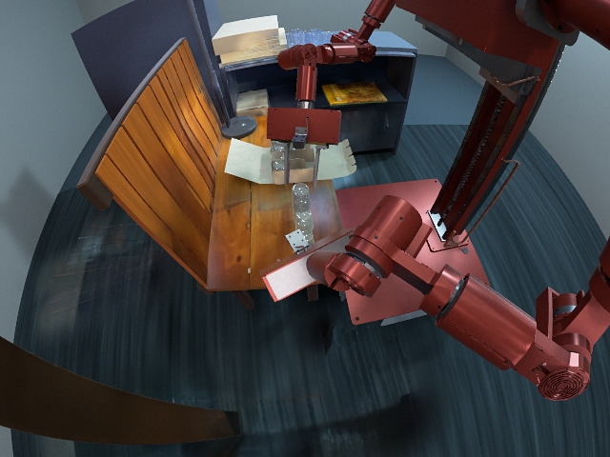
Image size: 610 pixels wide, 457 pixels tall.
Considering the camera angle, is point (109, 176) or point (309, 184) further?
point (309, 184)

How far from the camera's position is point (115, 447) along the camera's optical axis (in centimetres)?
69.8

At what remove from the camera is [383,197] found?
0.265m

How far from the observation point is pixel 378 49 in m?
1.005

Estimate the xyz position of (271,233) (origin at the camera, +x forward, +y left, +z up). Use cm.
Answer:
(80.3, 10.3, -1.6)

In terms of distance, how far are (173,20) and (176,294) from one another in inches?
48.33

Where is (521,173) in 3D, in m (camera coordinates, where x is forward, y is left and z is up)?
(1.511, -1.654, 0.418)

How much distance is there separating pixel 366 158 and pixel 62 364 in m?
2.250

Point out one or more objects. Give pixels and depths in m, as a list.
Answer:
- open cardboard box (254, 169): 0.933 m
- dark grey stand (241, 129): 1.085 m
- flat yellow-orange package (332, 91): 1.272 m

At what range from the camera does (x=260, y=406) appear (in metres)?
0.873

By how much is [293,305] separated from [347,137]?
0.962m

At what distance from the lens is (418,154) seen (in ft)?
5.296

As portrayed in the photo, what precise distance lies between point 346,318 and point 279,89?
125.6 centimetres

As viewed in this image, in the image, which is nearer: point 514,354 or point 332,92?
point 514,354

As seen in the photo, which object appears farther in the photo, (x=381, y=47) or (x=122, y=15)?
(x=381, y=47)

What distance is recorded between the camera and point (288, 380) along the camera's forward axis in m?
0.932

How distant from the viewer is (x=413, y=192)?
1.083 m

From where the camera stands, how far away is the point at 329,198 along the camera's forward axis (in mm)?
869
